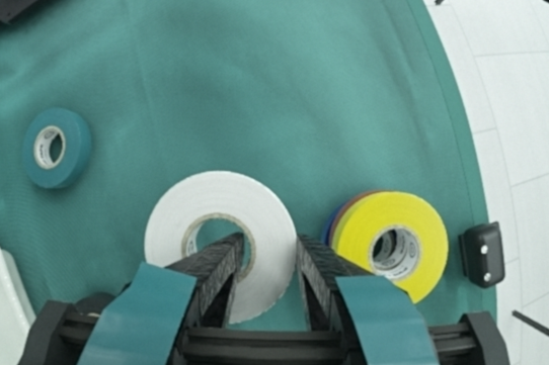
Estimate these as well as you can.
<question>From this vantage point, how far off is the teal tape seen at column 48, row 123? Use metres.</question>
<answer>0.228</answer>
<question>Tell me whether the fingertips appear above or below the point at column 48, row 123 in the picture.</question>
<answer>below</answer>
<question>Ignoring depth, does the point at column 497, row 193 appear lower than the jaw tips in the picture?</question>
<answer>no</answer>
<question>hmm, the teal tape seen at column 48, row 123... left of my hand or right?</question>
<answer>left</answer>
